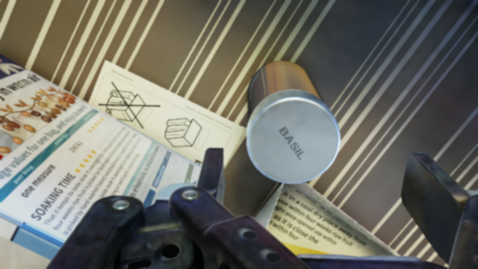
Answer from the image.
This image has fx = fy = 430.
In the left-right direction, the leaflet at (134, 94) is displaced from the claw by 101mm left.
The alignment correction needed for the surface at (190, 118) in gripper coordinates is 64mm left and 19mm down.
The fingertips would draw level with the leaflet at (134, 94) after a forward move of 120mm.
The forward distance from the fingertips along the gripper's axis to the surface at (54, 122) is 69mm.
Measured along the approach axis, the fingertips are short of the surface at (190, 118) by 119mm.
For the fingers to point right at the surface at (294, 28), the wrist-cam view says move up.
